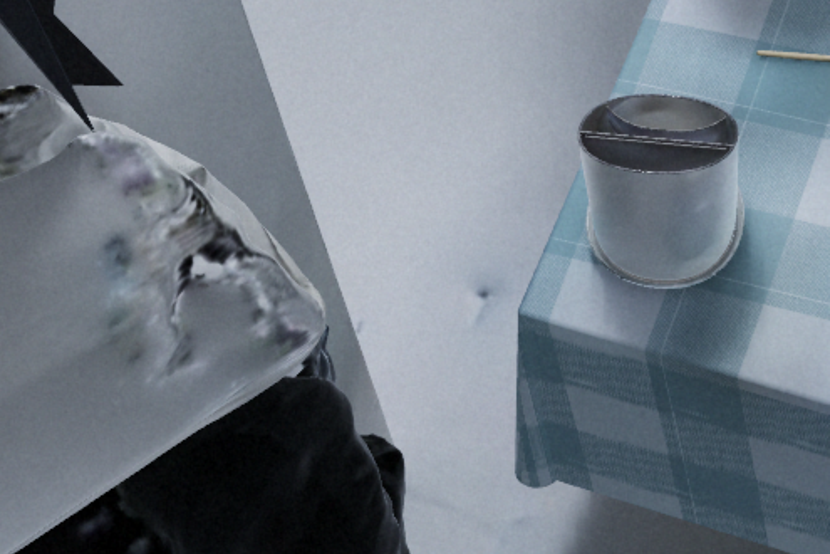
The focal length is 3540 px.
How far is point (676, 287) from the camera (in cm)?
266.5
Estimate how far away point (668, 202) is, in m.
2.550
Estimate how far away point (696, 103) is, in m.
2.634
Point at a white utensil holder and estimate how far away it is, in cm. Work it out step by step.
Pixel: (644, 155)
Edge pixels: (655, 94), (668, 288)
Size in pixels = sqrt((668 - 655)^2 + (288 - 94)^2) = 194 px
Real size: about 14.8 cm
Distance = focal length * real size / size in pixels = 3540 * 14.8 / 194 = 270.1 cm
